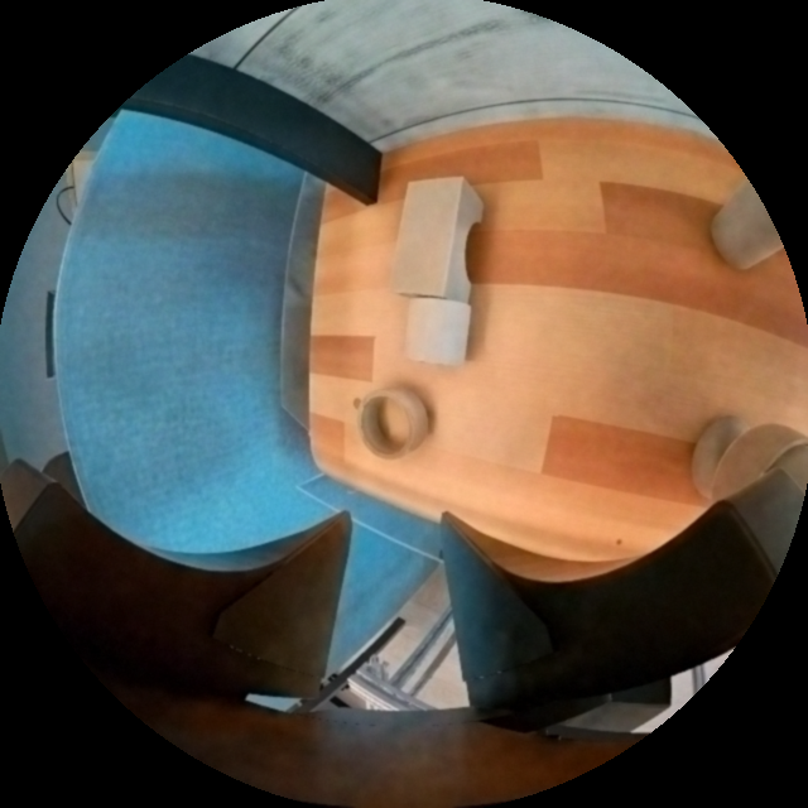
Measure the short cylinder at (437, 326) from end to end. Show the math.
Physical size ≈ 2.8 cm
Opposite edges: (433, 363), (441, 299)
Size in pixels = √((441 - 433)² + (363 - 299)²) = 64 px
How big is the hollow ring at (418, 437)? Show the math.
Physical size ≈ 4.0 cm
Opposite edges: (392, 387), (392, 459)
Size in pixels = 459 - 387 = 72 px
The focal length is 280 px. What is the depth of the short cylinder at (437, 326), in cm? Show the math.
Distance from the camera = focal length · physical size / size in pixels = 280 · 2.8 / 64 = 12.2 cm
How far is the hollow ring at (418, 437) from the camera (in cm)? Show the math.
Distance from the camera = focal length · physical size / size in pixels = 280 · 4.0 / 72 = 15.6 cm
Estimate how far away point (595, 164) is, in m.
0.08
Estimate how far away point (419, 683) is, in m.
0.42
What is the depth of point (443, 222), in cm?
10.4
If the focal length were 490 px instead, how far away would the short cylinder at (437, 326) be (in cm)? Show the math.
Distance from the camera = focal length · physical size / size in pixels = 490 · 2.8 / 64 = 21.4 cm
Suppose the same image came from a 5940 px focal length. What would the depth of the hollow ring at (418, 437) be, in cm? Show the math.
Distance from the camera = focal length · physical size / size in pixels = 5940 · 4.0 / 72 = 330.0 cm
